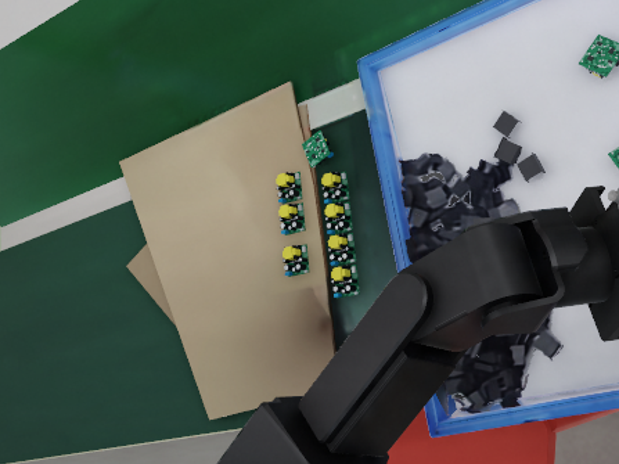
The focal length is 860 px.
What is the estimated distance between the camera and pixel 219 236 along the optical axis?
1137 millimetres

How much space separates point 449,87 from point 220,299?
410 millimetres

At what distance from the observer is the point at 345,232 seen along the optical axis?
101.9cm

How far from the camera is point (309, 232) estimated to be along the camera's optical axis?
104.6 centimetres

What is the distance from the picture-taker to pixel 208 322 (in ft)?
3.71

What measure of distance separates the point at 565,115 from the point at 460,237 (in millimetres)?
302

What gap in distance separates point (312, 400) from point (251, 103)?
551 millimetres

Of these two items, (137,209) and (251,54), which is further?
(137,209)

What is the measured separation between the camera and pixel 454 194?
2.993ft

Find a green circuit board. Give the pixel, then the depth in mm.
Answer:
(313,148), 1042 mm

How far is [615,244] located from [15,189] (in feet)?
3.69

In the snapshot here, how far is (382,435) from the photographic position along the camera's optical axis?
67.8cm

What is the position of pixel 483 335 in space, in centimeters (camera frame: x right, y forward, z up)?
(13.1, 64.6, -7.8)

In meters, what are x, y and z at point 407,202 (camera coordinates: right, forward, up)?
(0.109, 0.951, 0.032)

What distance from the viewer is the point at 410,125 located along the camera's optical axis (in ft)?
3.17

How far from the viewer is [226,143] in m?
1.15

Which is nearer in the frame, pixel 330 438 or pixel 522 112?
pixel 330 438

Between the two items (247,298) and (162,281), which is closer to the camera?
(247,298)
